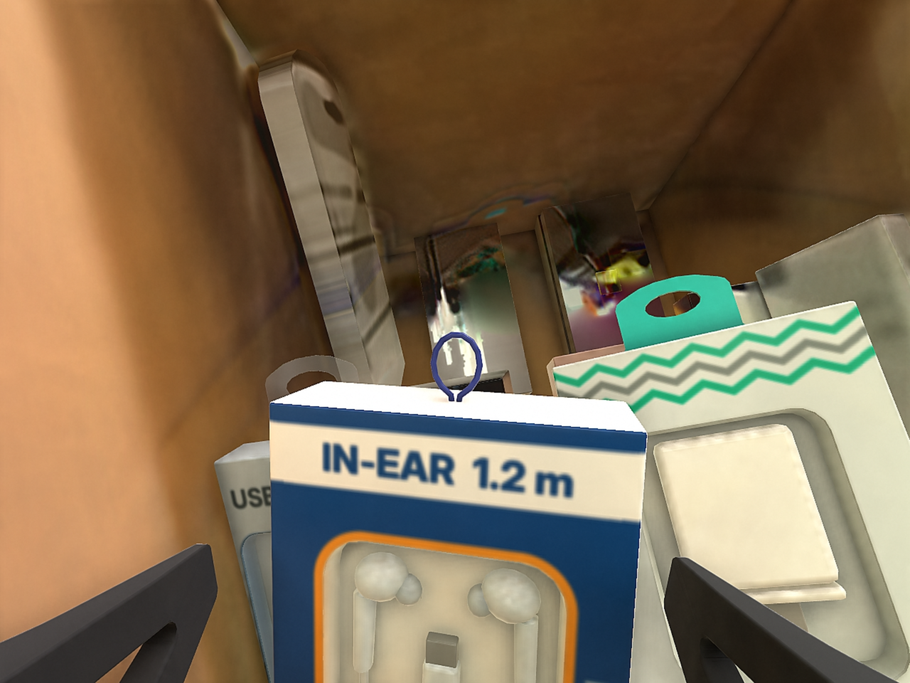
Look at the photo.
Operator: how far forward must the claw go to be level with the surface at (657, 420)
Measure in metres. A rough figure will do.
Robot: Around 0.05 m to go.
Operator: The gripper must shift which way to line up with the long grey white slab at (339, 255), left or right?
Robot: For the long grey white slab at (339, 255), it's left.
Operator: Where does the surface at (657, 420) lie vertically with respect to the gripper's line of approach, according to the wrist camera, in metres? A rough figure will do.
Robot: I'd say 0.01 m up.
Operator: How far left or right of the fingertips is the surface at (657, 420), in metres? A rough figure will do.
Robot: Approximately 0.07 m to the right.
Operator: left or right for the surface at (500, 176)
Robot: right
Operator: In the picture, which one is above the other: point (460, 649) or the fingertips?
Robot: In the picture, the fingertips are above point (460, 649).
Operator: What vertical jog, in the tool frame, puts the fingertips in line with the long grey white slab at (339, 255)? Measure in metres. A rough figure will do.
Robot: The TCP, moving up or down in the tool frame to center on the long grey white slab at (339, 255), needs to go 0.05 m up.
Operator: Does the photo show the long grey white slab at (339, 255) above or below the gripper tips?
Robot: In the photo, the long grey white slab at (339, 255) is above the gripper tips.
